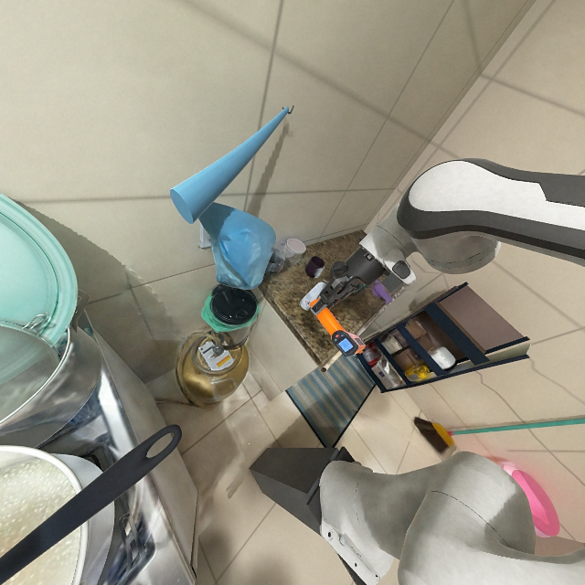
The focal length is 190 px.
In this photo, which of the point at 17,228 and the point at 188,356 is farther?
the point at 188,356

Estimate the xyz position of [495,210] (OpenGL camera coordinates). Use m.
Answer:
(0.198, 0.080, -0.184)

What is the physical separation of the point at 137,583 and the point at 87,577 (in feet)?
0.503

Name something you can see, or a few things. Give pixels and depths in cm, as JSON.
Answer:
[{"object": "gold-brown gas cylinder", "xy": [217, 369], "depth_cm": 97.6}, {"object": "orange infrared thermometer", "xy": [350, 342], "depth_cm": 40.6}, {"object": "blue plastic bag", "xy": [252, 250], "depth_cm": 55.1}, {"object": "black spatula", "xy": [115, 487], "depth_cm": 21.3}]

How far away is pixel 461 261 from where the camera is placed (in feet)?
0.898

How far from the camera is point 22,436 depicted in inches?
11.34

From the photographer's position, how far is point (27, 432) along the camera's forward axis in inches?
11.50

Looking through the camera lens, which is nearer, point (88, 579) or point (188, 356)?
point (88, 579)

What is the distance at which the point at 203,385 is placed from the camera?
38.09 inches

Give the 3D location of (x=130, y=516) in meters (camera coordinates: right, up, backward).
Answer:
(-0.292, -0.404, -0.341)

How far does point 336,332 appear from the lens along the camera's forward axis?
41.2 centimetres

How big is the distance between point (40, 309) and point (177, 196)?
0.301m

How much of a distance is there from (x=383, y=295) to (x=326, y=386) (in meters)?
0.918

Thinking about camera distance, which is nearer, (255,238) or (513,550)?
(513,550)

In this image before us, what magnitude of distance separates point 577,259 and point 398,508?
17.94 inches

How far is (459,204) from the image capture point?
203 mm

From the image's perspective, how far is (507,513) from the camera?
25.6cm

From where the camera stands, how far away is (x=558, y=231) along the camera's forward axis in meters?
0.156
